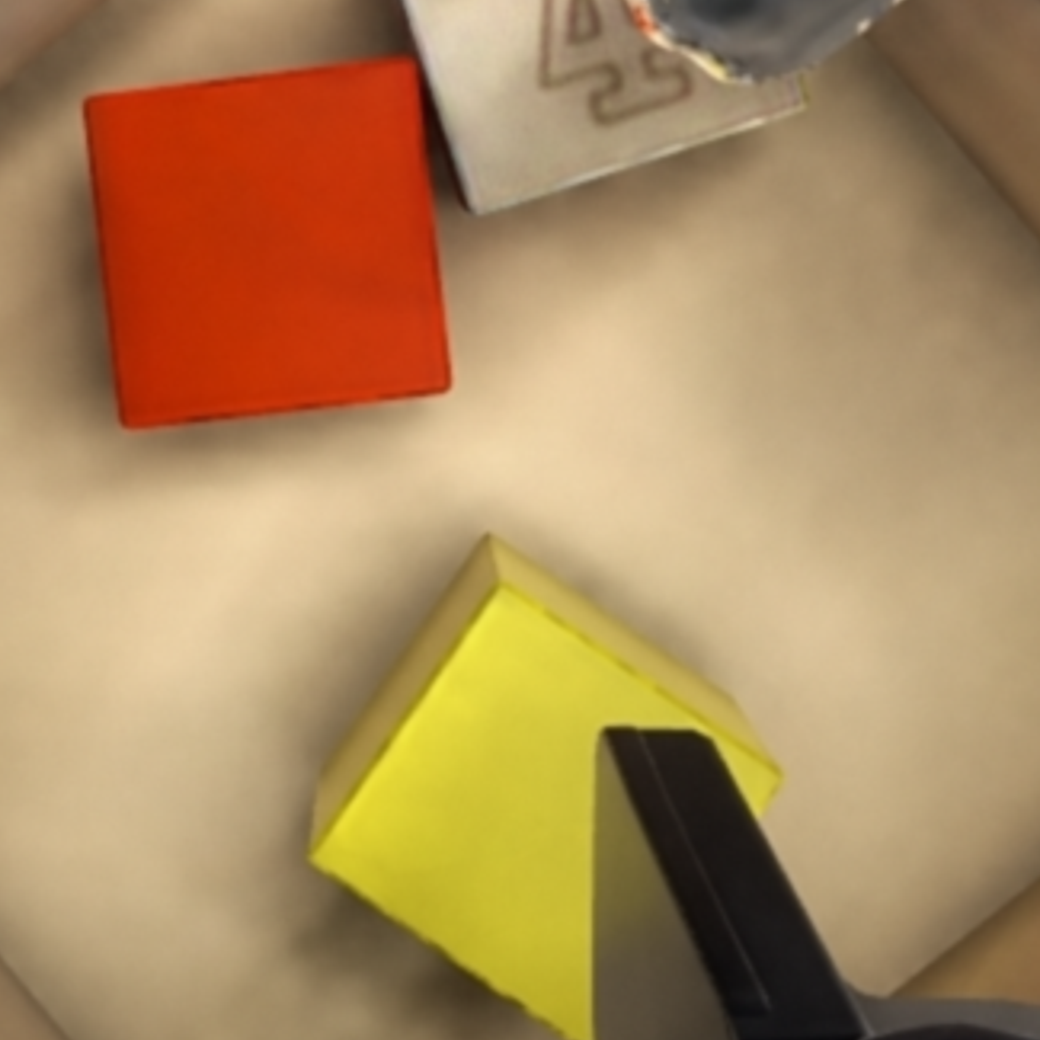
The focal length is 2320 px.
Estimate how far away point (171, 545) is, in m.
0.226
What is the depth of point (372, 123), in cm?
19.5
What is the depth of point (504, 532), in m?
0.224
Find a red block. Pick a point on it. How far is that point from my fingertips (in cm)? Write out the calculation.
Where the fingertips would meet: at (184, 883), depth ≈ 13.6 cm
Red block: at (328, 228), depth ≈ 19.6 cm
Ahead = object depth - fingertip depth = 19.6 - 13.6 = 6.0 cm
Right of the fingertips ≈ 1.0 cm
Down from the fingertips ≈ -3.9 cm
Distance = √(ahead² + right² + down²) = √(6.0² + 1.0² + (-3.9)²) = 7.2 cm
